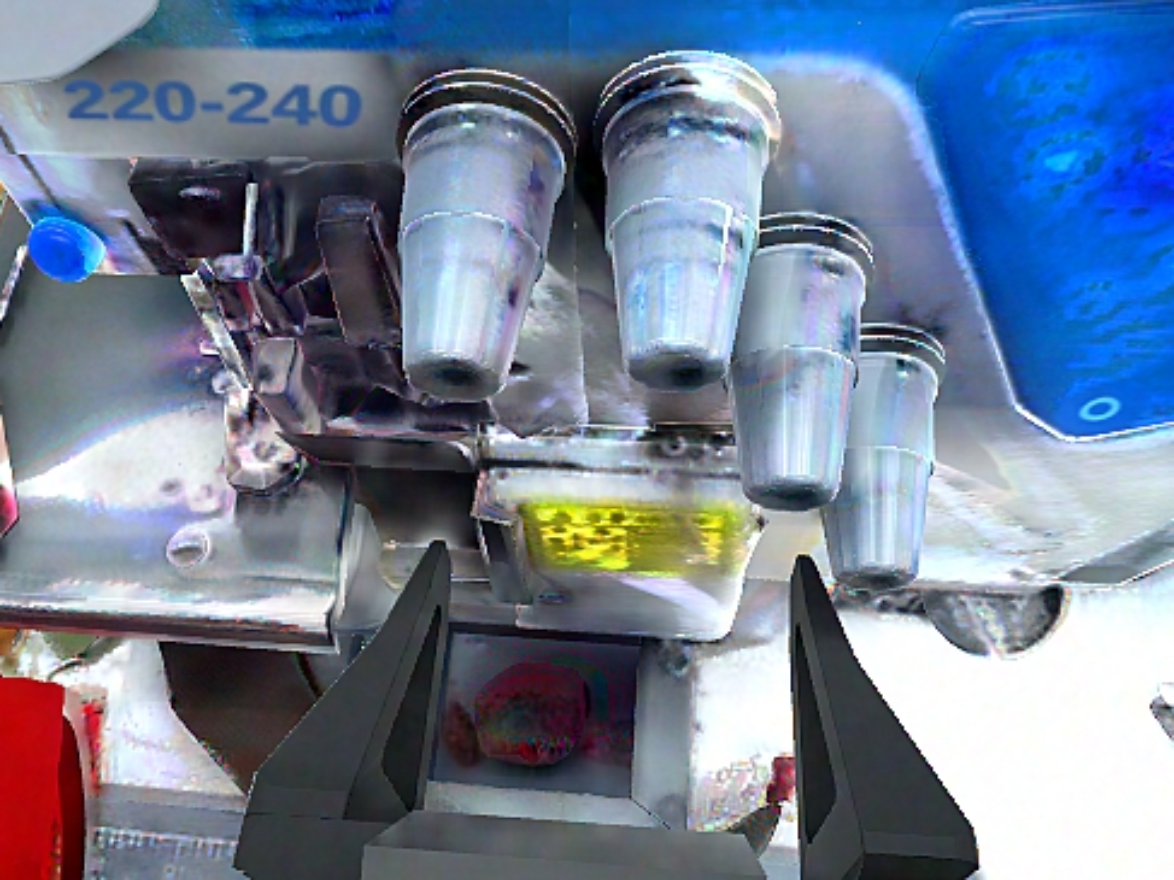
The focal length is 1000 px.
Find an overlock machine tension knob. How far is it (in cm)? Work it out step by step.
Pixel: (693, 273)
Edge pixels: (685, 84), (685, 392)
Apparent size = 392 - 84 = 308 px
True size ~ 4.4 cm
Distance from the camera = focal length * true size / apparent size = 1000 * 4.4 / 308 = 14.3 cm
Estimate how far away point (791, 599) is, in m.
0.237
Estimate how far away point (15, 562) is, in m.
0.246
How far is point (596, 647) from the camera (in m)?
0.455
